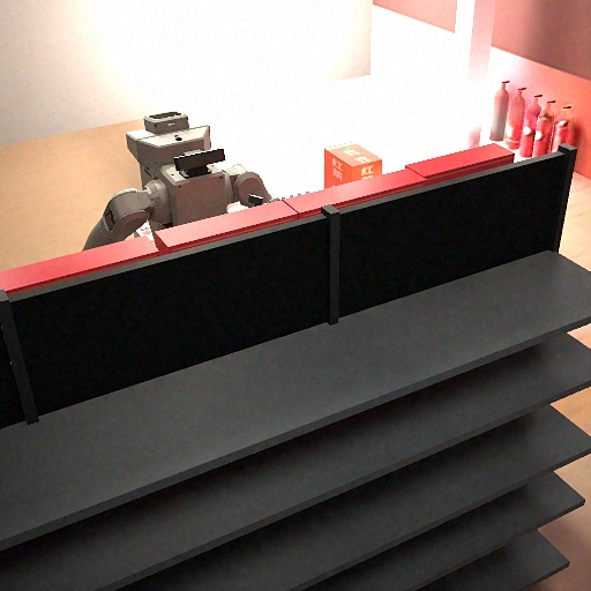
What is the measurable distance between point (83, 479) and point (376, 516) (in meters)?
1.056

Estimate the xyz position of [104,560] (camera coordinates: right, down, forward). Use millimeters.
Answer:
(-484, 671, 2016)

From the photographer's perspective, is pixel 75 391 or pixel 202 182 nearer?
pixel 75 391

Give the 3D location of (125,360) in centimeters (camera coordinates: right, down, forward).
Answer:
(-45.3, 17.4, 212.0)

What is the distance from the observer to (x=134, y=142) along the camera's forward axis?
9.061 feet

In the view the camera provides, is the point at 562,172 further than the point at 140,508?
Yes

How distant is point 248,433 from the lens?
200.2 centimetres

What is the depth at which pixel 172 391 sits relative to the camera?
2.146 meters

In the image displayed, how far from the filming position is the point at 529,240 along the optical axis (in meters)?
2.688

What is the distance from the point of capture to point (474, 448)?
9.221 ft

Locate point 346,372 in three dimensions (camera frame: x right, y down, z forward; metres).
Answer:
(0.142, 0.213, 2.204)

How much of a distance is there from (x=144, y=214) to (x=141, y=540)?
112.9 centimetres

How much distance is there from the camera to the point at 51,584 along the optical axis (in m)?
1.957

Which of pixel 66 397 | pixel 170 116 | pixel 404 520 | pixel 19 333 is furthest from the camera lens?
pixel 170 116

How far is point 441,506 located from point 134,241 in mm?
1294

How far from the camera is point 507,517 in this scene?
290.3 centimetres

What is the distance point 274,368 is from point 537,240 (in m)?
1.081

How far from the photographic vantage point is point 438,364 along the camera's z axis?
87.69 inches

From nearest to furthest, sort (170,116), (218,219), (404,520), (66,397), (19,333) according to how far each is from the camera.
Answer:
(19,333)
(66,397)
(218,219)
(404,520)
(170,116)

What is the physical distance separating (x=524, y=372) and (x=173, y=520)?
48.93 inches

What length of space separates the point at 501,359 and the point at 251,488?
1001mm

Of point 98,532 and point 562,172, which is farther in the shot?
point 562,172

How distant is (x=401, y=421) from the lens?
243.5cm
